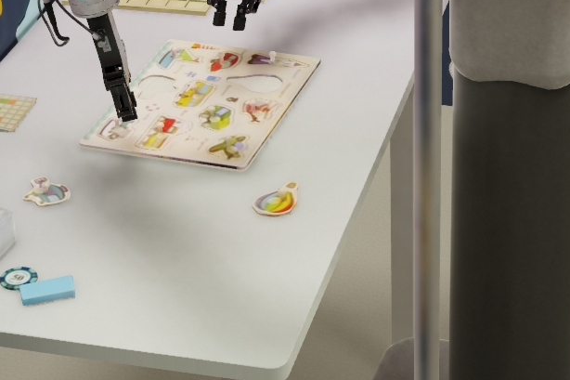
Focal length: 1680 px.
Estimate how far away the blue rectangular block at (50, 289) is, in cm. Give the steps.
Actual size ≈ 5.7 cm
Edges: (20, 296), (74, 285)
Size in the image = sqrt((74 - 20)^2 + (296 - 285)^2) = 55 px
Distance = focal length * actual size / size in the image = 1680 * 5.7 / 55 = 174.1 cm
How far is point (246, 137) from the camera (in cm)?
204.0
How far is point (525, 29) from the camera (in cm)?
184.2
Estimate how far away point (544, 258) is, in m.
2.004
